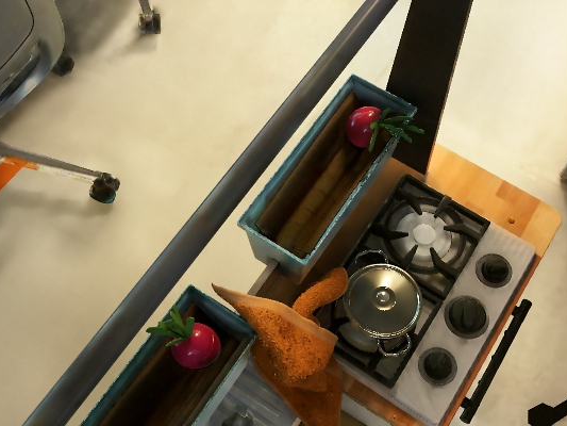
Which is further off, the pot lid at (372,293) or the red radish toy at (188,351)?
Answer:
the pot lid
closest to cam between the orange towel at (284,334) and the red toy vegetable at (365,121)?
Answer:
the orange towel
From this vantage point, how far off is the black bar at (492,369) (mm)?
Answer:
roughly 1067mm
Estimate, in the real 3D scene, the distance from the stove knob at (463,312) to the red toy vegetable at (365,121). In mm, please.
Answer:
roughly 279mm
